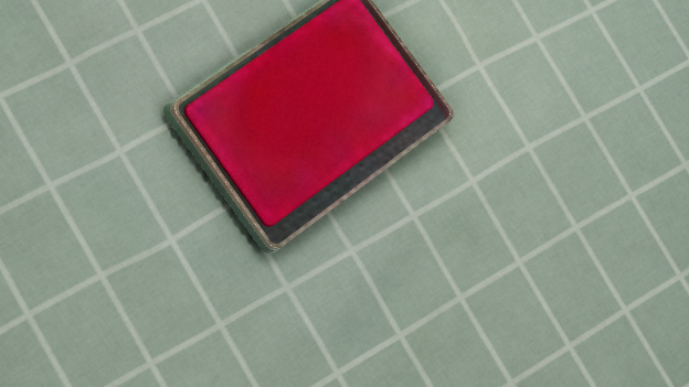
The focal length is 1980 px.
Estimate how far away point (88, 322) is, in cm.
88.0
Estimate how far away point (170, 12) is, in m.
0.942
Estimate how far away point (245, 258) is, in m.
0.915
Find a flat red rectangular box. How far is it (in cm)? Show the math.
Location: (265, 137)
Opposite edges: (257, 41), (362, 186)
Size in the image = sqrt((362 - 257)^2 + (186 - 41)^2) = 179 px
Actual size: about 8.4 cm
Depth = focal length * actual size / size in the image = 1980 * 8.4 / 179 = 92.9 cm
